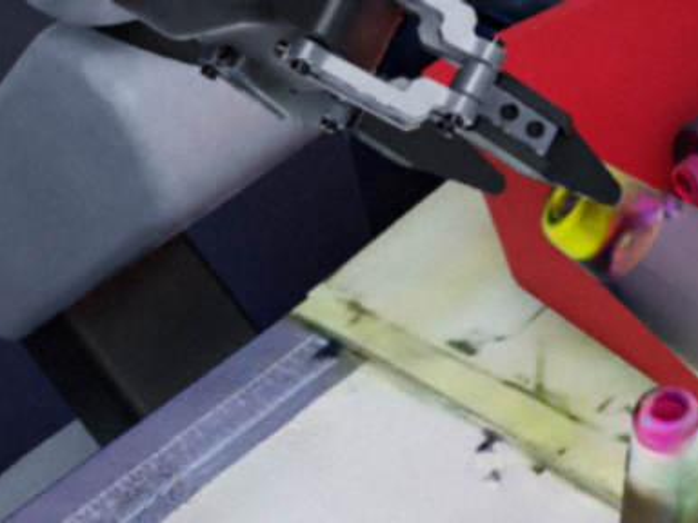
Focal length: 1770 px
Tell me the distance between the tapered cylinder at (682, 473) and the spot at (75, 204).
=> 528 mm
The spot at (195, 360) from the spot at (642, 298), distance?
=> 796 mm
How far away does the tapered cylinder at (682, 473) sit from the point where this was shot?
=> 694 mm
Please tell me the depth of the spot at (195, 360) as seen from the camera.
=> 1353 mm
Distance, the spot at (537, 48) to the spot at (180, 331)?
=> 513 mm
In this image, which is closer: the spot at (75, 204) or the spot at (642, 298)?
=> the spot at (642, 298)
